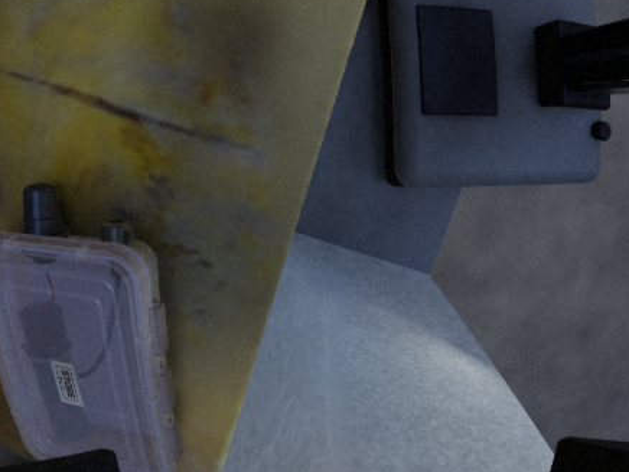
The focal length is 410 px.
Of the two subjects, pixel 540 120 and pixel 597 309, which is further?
pixel 597 309

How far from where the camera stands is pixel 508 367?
105.5cm

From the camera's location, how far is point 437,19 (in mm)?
614

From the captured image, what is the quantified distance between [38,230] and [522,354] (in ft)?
3.990

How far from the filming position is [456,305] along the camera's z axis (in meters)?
0.989

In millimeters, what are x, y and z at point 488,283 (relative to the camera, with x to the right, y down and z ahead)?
(447, 127, 976)

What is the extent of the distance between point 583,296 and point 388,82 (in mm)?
849

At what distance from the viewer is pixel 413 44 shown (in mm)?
634

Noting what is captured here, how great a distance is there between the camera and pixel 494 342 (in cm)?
102.8

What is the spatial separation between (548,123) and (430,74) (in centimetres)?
26.5

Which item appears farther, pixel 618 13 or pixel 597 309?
pixel 597 309

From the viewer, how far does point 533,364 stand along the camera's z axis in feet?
3.472

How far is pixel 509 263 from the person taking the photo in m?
0.963

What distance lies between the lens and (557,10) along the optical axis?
611mm

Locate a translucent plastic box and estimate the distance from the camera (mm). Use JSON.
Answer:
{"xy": [69, 399], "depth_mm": 121}

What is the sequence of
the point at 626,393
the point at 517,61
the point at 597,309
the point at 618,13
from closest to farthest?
the point at 517,61
the point at 618,13
the point at 597,309
the point at 626,393

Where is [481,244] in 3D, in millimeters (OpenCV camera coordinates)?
(412, 25, 946)

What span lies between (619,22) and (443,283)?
71.5 cm
